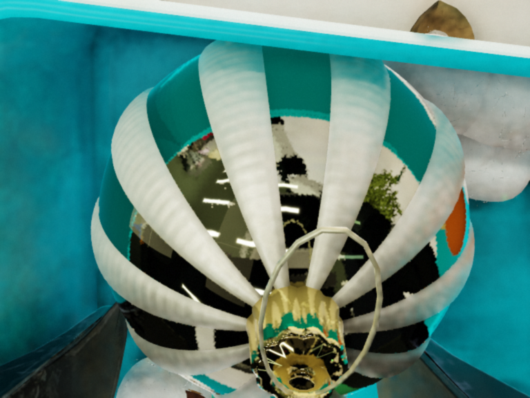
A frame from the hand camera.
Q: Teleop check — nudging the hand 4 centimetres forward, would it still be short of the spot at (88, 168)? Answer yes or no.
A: no
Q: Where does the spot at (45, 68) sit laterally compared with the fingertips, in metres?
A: left: 0.040 metres
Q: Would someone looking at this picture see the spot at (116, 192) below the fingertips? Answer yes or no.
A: no
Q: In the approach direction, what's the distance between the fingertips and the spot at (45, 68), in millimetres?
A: about 12 millimetres
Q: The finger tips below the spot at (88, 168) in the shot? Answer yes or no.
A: yes
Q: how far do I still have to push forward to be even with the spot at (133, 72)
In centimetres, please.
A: about 3.0 centimetres
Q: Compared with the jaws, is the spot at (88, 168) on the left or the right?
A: left
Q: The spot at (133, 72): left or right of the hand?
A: left
